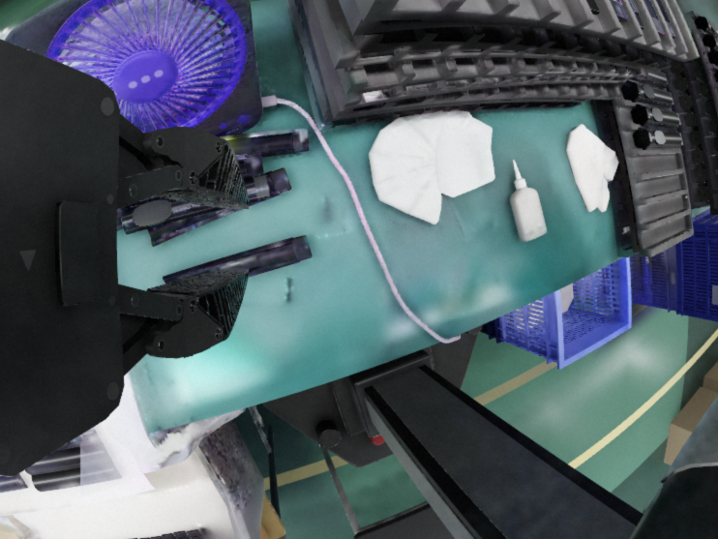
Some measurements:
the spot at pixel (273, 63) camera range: 30 centimetres
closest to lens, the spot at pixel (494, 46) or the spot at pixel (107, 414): the spot at pixel (107, 414)
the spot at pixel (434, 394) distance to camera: 61 centimetres
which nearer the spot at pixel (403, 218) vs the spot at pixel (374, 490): the spot at pixel (403, 218)
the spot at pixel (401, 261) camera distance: 34 centimetres
